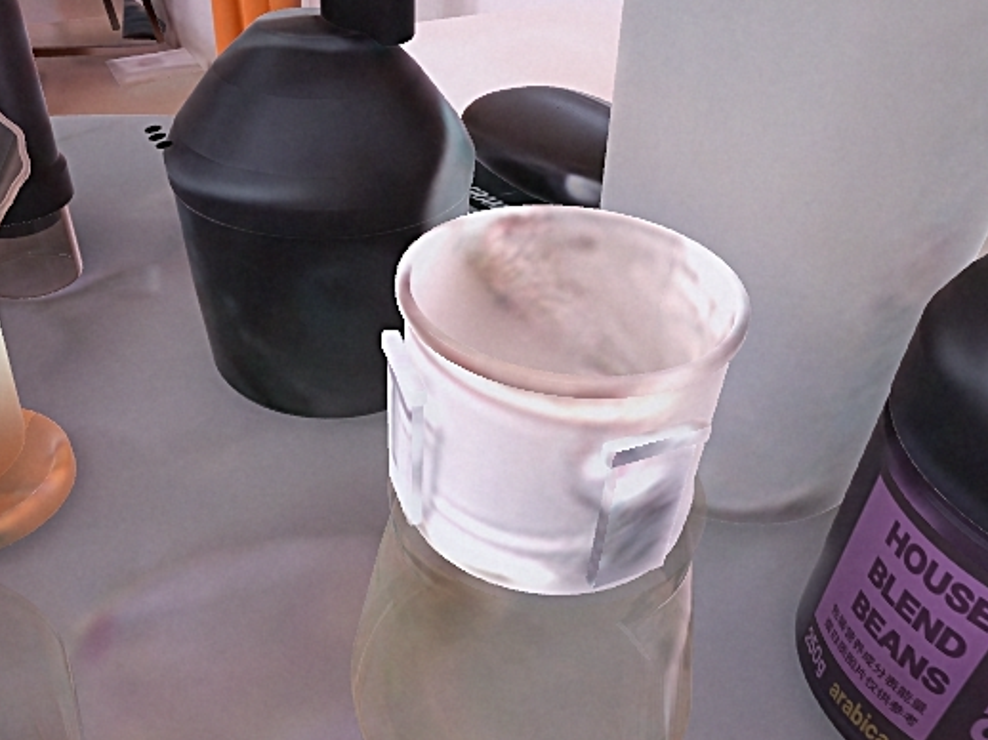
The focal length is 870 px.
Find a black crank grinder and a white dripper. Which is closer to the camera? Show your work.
Black crank grinder: at (262, 195), depth ~ 28.4 cm
White dripper: at (538, 313), depth ~ 20.1 cm
Comparison: 20.1 < 28.4
Answer: white dripper
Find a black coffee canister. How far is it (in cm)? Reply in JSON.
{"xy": [884, 643], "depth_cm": 22.3}
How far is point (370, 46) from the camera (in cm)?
29.3
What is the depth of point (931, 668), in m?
0.212
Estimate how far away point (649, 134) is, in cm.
25.2
